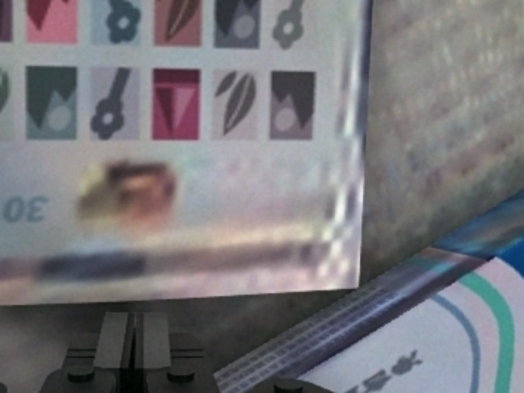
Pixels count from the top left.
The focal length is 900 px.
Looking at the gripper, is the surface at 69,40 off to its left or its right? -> left
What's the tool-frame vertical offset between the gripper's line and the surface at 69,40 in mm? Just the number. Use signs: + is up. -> 69
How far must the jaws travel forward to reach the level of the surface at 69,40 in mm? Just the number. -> 5
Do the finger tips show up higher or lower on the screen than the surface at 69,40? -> lower
